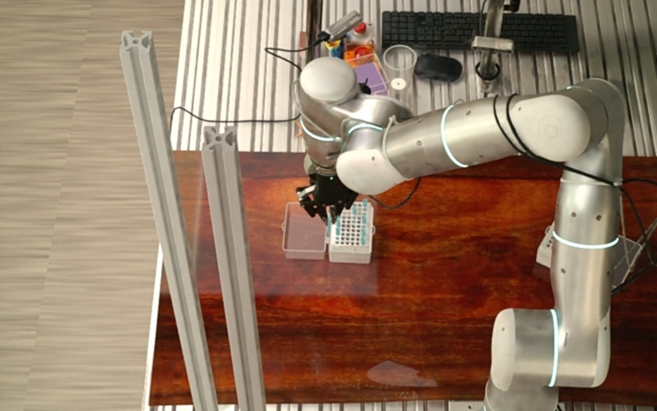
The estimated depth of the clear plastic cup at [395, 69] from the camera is 281 centimeters.
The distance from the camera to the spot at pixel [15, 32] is 402 centimeters.
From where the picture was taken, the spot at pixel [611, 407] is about 245 centimeters away.
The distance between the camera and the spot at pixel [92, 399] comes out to 328 centimeters.
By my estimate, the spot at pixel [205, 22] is 302 centimeters from the camera.
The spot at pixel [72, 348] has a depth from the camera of 337 centimeters.
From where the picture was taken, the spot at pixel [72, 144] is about 376 centimeters away.
